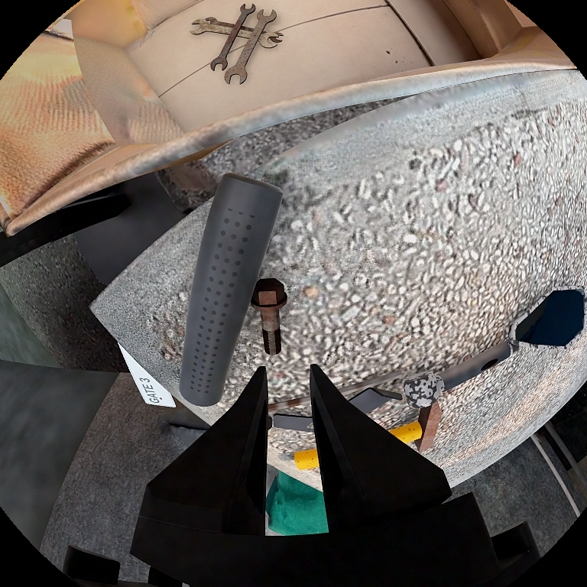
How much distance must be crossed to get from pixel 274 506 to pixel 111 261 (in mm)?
1039

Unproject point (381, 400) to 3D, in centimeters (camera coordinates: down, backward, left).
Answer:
(8.3, -17.3, -6.8)

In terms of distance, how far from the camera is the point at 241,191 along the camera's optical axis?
85 mm

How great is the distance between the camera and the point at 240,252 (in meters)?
0.095

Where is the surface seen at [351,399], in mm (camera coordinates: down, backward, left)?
(78, -169, -42)

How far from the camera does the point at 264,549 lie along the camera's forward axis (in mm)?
26

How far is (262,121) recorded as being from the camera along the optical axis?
0.056 metres

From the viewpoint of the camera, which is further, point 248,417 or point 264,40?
point 264,40

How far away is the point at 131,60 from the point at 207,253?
1.331 ft

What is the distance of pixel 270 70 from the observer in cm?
23.9

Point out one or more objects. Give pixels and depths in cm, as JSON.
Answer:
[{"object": "dark grey metal bracket", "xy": [366, 399], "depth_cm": 17.0}, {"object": "dark grey handle grip", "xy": [213, 311], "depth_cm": 10.5}, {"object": "rusty brown bolt", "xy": [274, 289], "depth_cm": 11.6}, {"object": "thin rod", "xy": [345, 390], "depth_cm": 16.4}, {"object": "dark mirror", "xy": [551, 322], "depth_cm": 13.7}, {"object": "rusty wrench", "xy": [261, 27], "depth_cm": 19.4}]

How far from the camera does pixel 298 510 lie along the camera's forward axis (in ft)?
1.598

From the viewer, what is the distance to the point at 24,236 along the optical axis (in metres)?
0.292

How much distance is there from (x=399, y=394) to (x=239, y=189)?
17.3cm

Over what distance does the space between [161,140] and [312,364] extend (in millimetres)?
280

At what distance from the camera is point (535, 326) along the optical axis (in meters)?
0.140

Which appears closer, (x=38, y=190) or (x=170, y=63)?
(x=38, y=190)

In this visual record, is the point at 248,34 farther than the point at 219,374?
Yes
